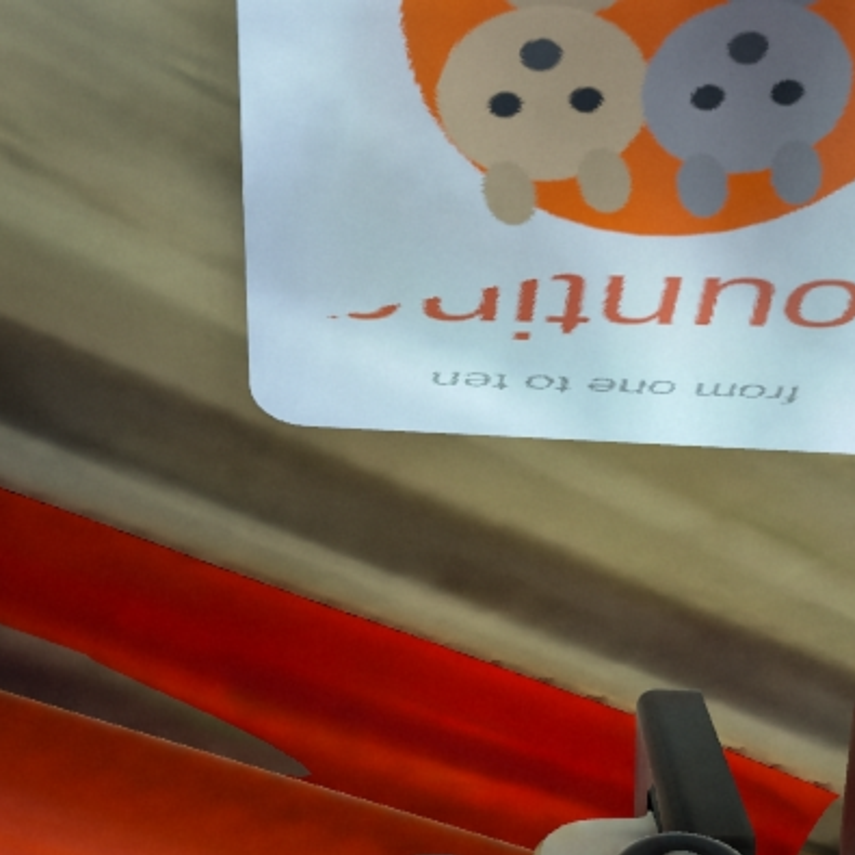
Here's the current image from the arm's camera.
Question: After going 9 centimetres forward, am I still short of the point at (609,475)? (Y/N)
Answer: N

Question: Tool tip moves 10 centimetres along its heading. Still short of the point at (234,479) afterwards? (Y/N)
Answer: N

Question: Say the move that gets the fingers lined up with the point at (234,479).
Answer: 6.9 centimetres to the left / 1.8 centimetres up

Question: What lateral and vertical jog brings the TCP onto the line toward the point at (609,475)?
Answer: 1.3 centimetres to the left / 1.8 centimetres up

